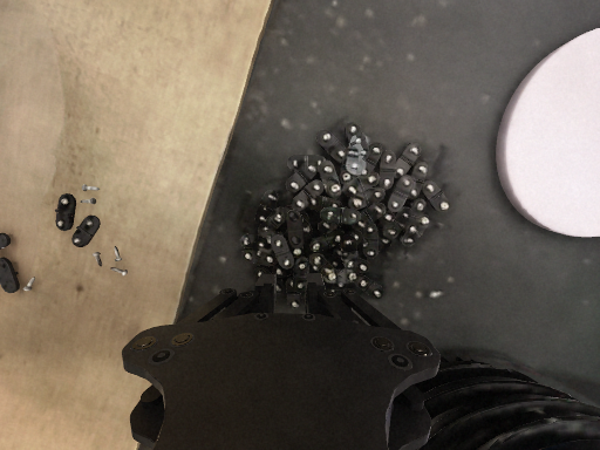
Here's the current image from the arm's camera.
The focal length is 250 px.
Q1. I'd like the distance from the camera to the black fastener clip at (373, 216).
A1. Roughly 15.1 cm from the viewpoint.

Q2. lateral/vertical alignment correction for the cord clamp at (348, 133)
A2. 3.4 cm right and 8.7 cm up to line up with the cord clamp at (348, 133).

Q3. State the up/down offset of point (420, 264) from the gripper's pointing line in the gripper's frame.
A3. About 0.4 cm up.

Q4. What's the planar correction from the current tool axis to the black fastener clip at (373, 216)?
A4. The in-plane displacement from the gripper axis to the black fastener clip at (373, 216) amounts to 5.0 cm right and 3.8 cm up.

